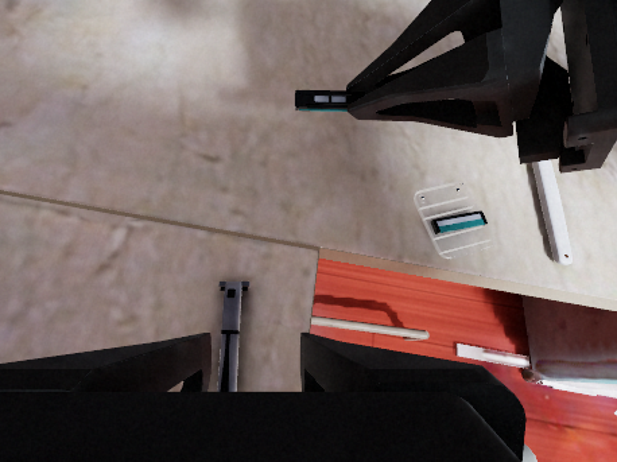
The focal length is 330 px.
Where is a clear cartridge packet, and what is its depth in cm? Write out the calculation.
Pixel: (458, 210)
Opposite edges: (437, 184), (470, 254)
Span in pixels = sqrt((470 - 437)**2 + (254 - 184)**2) = 77 px
Real span ~ 5.7 cm
Depth = focal length * real span / span in pixels = 330 * 5.7 / 77 = 24.4 cm
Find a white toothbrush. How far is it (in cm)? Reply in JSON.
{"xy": [562, 236], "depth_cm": 24.4}
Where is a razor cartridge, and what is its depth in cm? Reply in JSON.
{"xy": [332, 97], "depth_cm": 19.1}
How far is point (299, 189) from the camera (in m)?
0.257
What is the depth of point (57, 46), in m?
0.299
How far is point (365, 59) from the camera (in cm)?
31.2
